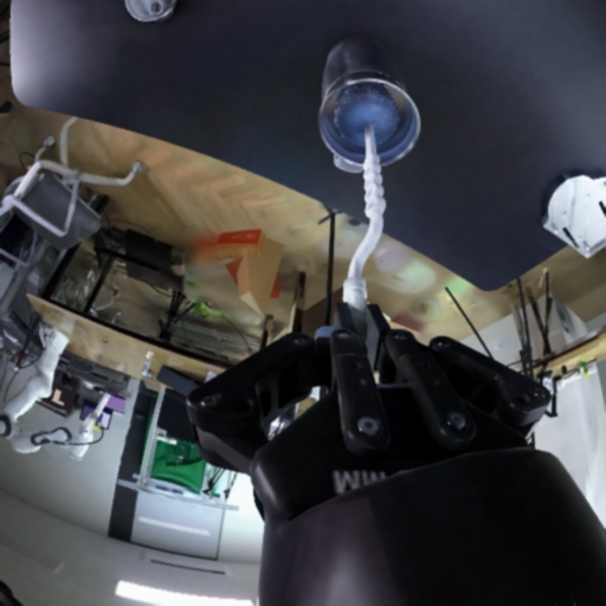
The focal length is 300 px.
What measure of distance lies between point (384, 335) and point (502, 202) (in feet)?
1.80

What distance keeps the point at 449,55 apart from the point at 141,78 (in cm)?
47.8

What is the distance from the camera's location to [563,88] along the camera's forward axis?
0.857 ft

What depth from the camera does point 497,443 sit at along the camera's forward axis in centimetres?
6.8

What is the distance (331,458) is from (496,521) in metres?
0.05

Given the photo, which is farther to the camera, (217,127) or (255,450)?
(217,127)

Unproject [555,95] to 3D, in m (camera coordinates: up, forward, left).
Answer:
(0.329, 0.278, -0.400)

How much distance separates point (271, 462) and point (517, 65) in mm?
542

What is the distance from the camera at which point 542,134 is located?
344mm

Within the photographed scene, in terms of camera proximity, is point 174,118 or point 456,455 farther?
point 174,118

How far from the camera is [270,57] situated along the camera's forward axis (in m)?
0.34

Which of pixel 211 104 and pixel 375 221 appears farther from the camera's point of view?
pixel 211 104

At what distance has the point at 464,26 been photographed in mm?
245

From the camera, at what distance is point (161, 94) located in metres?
0.38

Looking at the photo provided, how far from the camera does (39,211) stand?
0.99 meters

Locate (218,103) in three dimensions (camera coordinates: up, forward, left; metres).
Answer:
(0.323, 0.405, 0.137)

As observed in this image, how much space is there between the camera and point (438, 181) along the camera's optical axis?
485mm
